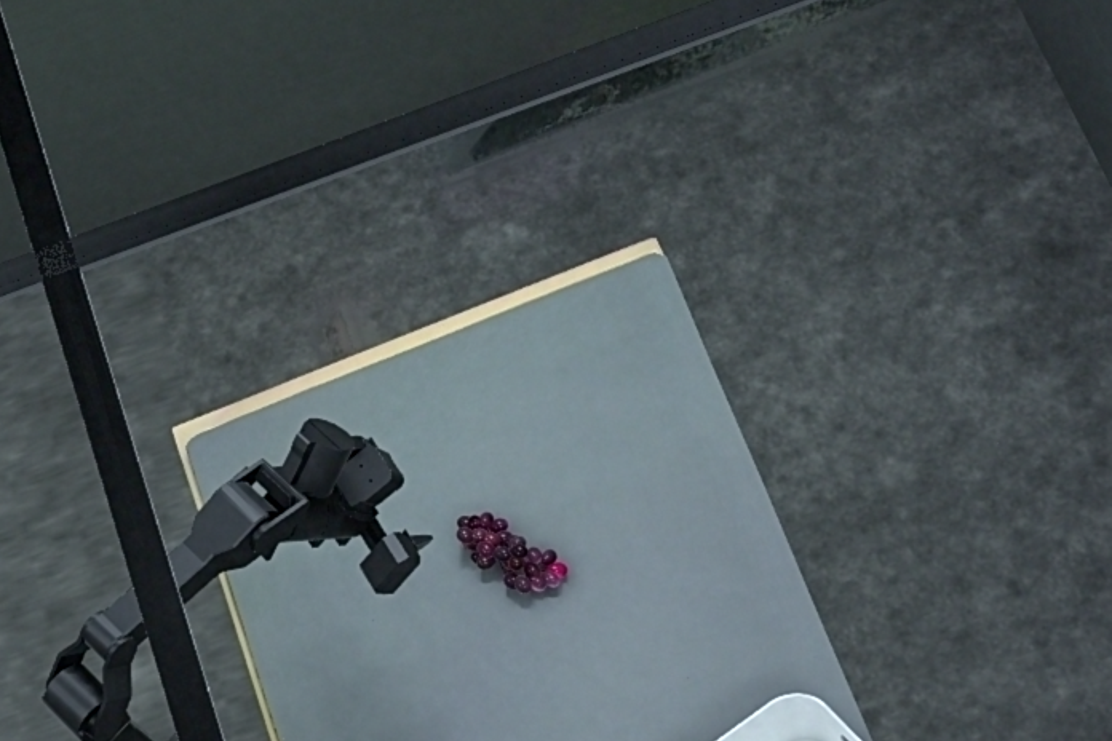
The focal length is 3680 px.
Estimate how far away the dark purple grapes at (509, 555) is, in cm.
430.4
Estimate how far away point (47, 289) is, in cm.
202.1
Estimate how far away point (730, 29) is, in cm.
200.6
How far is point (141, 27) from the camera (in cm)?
507.9
